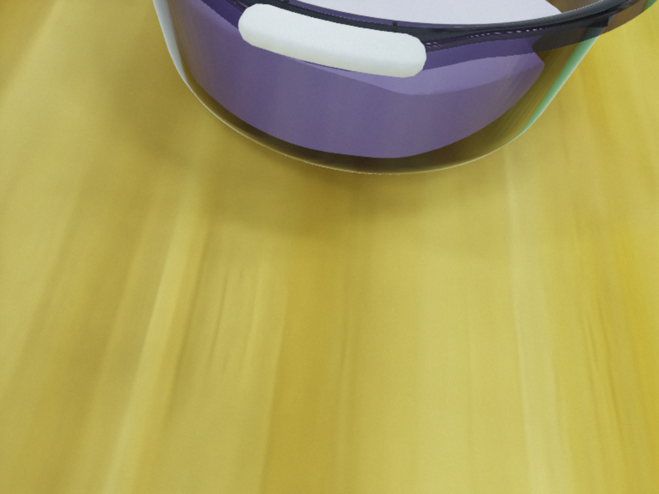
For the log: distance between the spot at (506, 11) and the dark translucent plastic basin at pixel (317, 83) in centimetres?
13.1 cm
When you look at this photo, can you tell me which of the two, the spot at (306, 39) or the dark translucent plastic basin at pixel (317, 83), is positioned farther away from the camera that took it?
The dark translucent plastic basin at pixel (317, 83)
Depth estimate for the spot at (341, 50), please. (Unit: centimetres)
37.9 cm
